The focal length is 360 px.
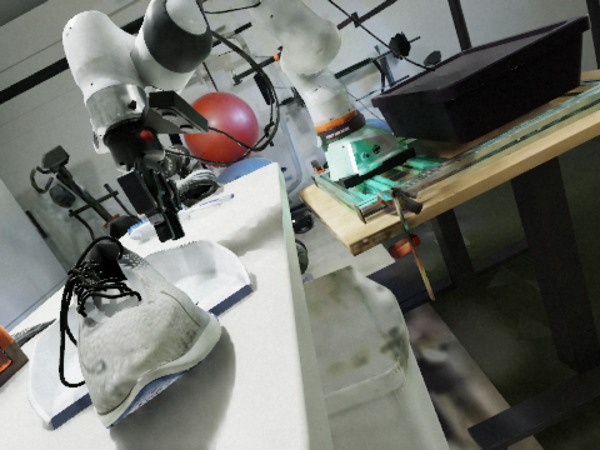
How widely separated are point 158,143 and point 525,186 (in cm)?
78.5

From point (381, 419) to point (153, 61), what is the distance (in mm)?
667

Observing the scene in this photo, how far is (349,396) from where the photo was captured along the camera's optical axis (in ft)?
1.85

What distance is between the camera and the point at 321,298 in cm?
82.1

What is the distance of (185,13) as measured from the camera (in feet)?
1.63

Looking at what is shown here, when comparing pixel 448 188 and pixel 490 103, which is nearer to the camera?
pixel 448 188

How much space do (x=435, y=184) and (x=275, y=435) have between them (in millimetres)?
706

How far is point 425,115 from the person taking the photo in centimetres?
98.0

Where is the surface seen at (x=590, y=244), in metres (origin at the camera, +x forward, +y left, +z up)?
(1.570, -1.194, -0.081)

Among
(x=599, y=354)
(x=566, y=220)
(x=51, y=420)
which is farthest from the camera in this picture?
(x=599, y=354)

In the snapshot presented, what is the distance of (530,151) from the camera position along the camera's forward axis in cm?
78.7

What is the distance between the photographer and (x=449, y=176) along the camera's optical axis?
810 mm

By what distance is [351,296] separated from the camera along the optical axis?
77.7 cm

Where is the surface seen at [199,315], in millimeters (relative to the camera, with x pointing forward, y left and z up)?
(311, 89, -80)

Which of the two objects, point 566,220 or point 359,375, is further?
point 566,220

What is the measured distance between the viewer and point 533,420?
0.94m

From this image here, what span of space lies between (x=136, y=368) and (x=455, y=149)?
986mm
